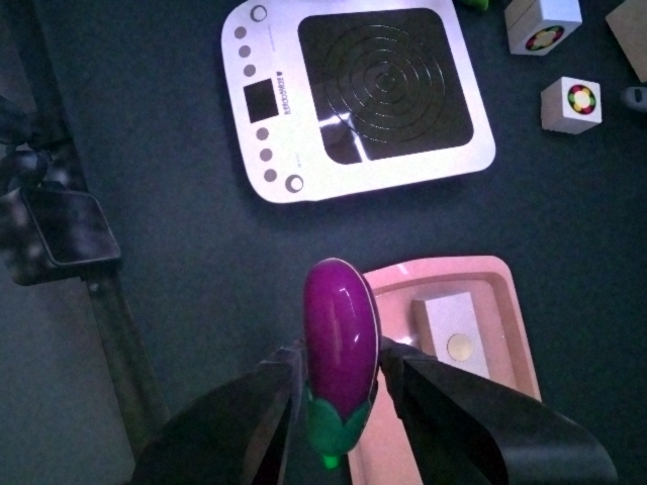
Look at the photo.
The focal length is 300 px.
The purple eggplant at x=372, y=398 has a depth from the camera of 12.4 cm.
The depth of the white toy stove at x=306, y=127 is 20.5 cm.
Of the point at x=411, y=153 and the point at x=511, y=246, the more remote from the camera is the point at x=511, y=246.
